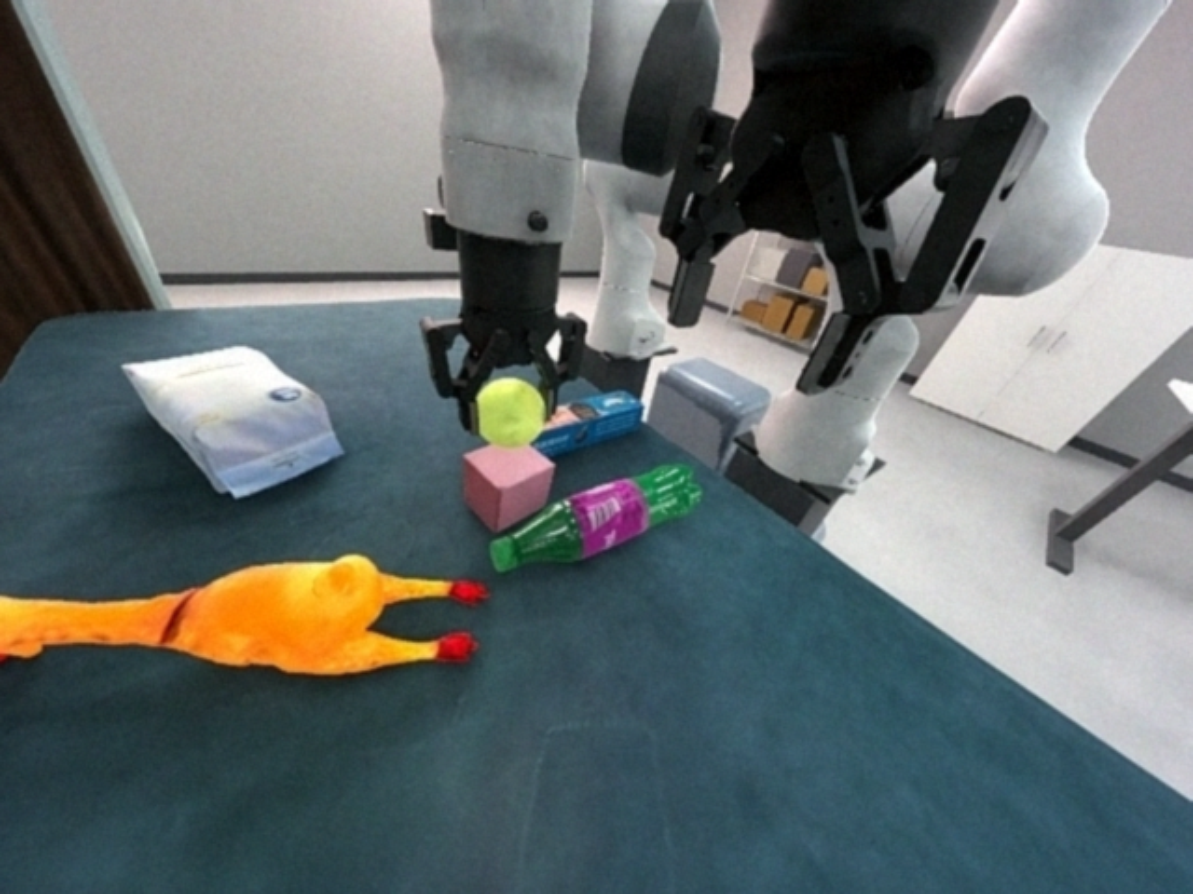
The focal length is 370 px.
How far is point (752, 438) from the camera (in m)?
0.63
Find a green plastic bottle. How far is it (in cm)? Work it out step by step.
Position in the image: (582, 535)
Edges: (595, 488), (615, 543)
Span in the image = √((615 − 595)² + (543 − 488)²) = 59 px
Physical span ≈ 5.9 cm
Depth = focal length × physical span ÷ span in the image = 370 × 5.9 ÷ 59 = 37.0 cm
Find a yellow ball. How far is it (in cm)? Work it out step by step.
Position in the image: (507, 414)
Edges: (509, 378), (514, 448)
Span in the image = √((514 − 509)² + (448 − 378)²) = 70 px
Physical span ≈ 6.5 cm
Depth = focal length × physical span ÷ span in the image = 370 × 6.5 ÷ 70 = 34.4 cm
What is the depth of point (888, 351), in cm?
45.1
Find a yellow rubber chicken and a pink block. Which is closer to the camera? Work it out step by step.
Yellow rubber chicken: pixel (301, 613), depth ≈ 24.5 cm
Pink block: pixel (494, 496), depth ≈ 36.5 cm
Comparison: 24.5 < 36.5
Answer: yellow rubber chicken
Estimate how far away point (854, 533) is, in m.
1.61
